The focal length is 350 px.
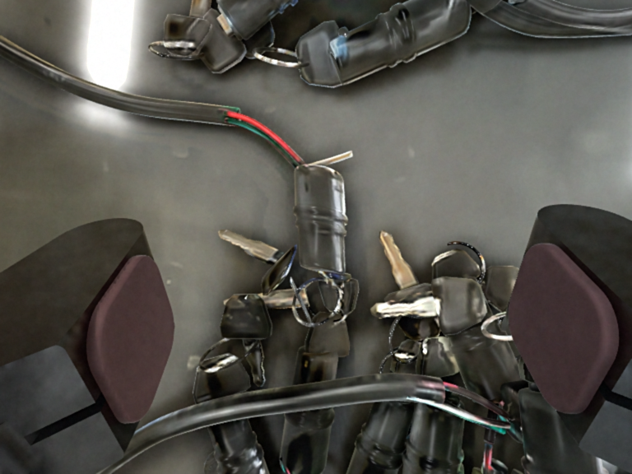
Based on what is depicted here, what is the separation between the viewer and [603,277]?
0.064 meters

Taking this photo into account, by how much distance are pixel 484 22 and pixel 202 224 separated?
0.579 feet

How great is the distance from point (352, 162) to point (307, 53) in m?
0.056

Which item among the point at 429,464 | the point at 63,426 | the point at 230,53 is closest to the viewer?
the point at 63,426

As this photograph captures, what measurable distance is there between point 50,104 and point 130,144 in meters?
0.044

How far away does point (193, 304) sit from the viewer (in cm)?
17.5

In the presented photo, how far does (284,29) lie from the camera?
6.89 inches

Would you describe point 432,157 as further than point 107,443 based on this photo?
Yes

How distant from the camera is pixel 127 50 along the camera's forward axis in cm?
17.4

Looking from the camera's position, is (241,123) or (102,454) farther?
(241,123)

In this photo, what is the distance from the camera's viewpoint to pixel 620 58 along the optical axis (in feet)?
0.585

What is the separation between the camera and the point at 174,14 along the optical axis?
167 millimetres

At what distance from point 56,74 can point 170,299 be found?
119mm

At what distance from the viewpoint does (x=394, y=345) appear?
0.580 feet

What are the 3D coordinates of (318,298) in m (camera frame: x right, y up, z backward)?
(0.001, -0.031, -0.176)

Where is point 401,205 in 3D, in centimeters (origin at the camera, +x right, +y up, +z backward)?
(4.3, 1.6, -17.7)

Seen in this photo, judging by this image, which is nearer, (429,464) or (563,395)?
(563,395)

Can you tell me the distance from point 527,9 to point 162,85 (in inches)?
7.02

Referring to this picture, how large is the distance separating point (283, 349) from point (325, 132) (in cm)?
11.2

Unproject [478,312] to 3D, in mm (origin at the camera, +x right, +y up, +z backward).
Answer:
(69, -32, -147)

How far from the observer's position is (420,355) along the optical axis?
15.6cm

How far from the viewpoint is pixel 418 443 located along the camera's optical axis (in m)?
0.151

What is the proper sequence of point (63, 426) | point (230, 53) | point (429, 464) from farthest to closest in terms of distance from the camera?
point (230, 53), point (429, 464), point (63, 426)
